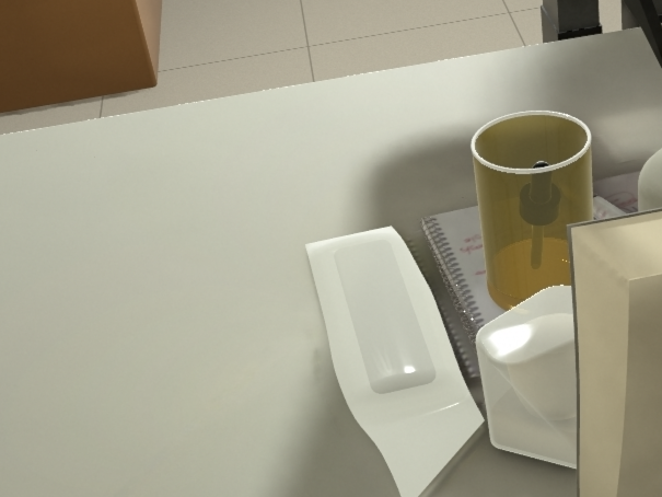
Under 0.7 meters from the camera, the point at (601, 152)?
No
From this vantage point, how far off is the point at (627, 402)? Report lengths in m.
The depth is 0.440 meters.
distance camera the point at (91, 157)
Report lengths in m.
I'd estimate 1.028 meters.
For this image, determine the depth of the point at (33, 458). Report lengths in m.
Depth: 0.741 meters.
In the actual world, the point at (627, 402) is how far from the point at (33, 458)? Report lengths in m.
Best guess: 0.407 meters.
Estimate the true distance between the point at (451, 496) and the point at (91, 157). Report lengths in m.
I get 0.482 meters.
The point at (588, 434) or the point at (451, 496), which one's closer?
That's the point at (588, 434).
